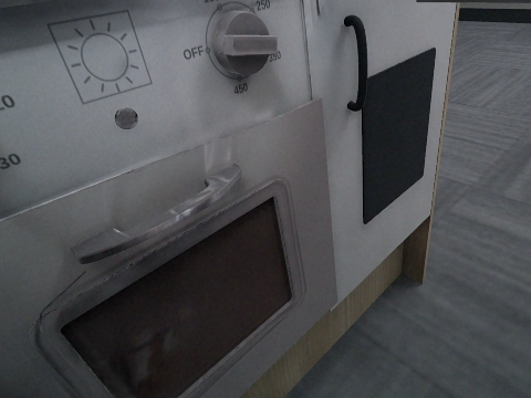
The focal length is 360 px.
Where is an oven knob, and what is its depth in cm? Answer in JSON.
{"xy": [247, 46], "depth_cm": 24.2}
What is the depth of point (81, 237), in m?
0.224
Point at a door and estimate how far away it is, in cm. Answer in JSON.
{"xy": [394, 135], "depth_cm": 47.0}
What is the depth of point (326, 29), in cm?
32.2
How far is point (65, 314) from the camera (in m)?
0.233
